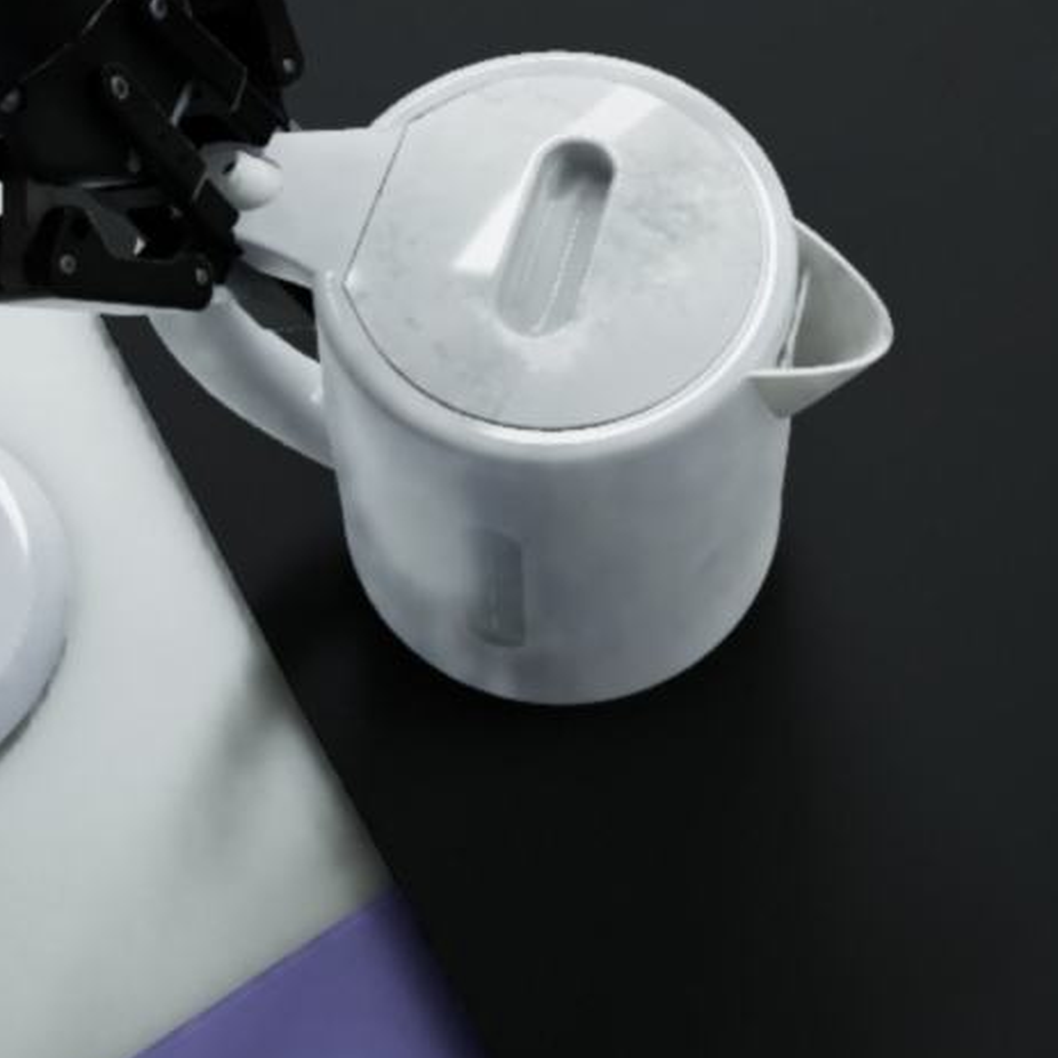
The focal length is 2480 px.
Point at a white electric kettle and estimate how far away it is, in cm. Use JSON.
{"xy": [604, 369], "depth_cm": 60.1}
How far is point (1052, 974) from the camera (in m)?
0.688
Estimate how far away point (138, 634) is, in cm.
78.8
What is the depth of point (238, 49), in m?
0.677
